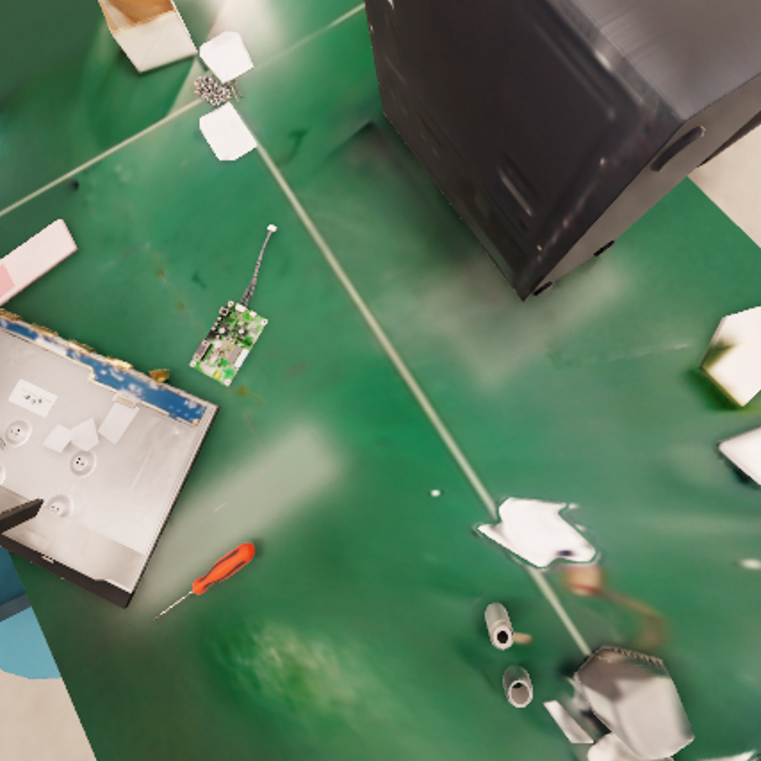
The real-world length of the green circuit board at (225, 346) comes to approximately 4.5 in.
